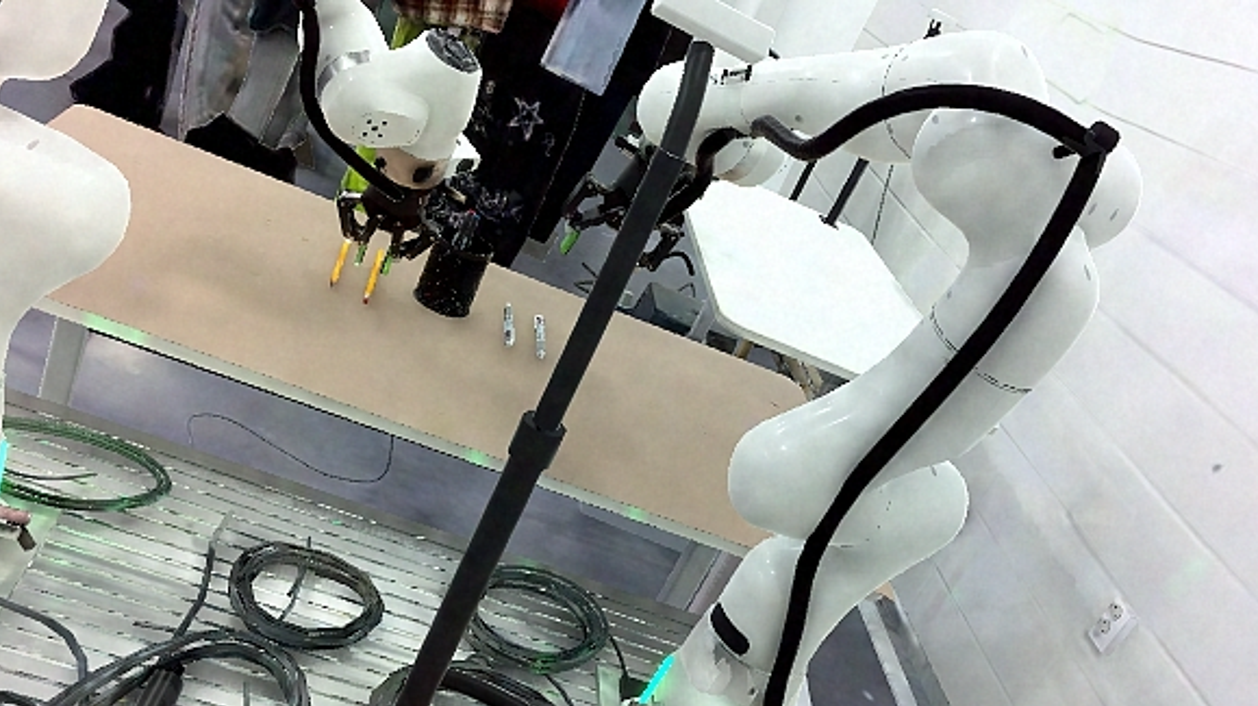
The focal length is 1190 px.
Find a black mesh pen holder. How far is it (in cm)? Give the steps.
Location: (476, 263)
Endpoints: (426, 261), (479, 283)
Size in the image = sqrt((479 - 426)**2 + (283 - 261)**2) = 57 px
Physical size ~ 7.8 cm
Depth = focal length * physical size / size in the image = 1190 * 7.8 / 57 = 162.8 cm
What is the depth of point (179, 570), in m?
1.190
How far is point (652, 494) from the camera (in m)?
1.432
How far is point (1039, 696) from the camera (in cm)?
269.9
